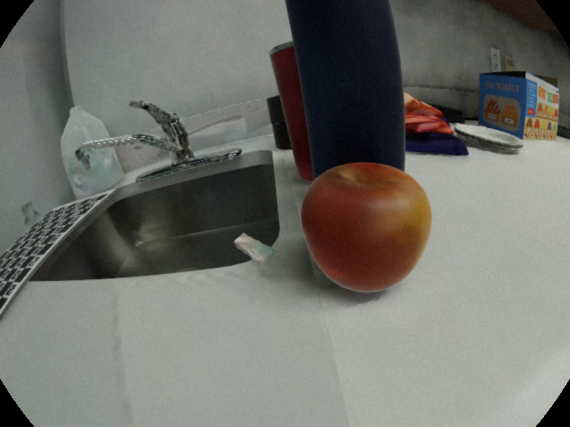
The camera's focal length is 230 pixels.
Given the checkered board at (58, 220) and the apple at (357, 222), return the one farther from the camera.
the checkered board

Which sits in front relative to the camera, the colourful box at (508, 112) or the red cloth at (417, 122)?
the red cloth

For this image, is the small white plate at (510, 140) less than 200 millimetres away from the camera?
no

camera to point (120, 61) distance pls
around 419 millimetres

